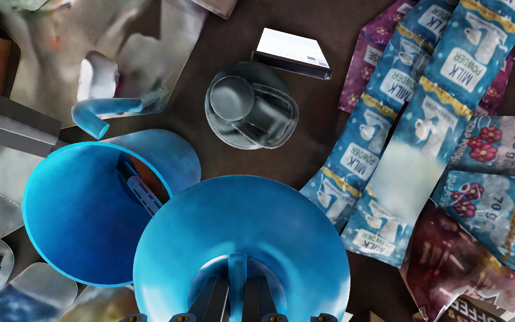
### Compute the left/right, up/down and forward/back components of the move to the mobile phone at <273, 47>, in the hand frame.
Right 1.1 inches; up 7.4 inches; forward 4.8 inches

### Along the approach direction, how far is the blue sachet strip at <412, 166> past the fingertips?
7.0 inches

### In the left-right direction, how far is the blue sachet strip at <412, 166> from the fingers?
Right 7.4 inches

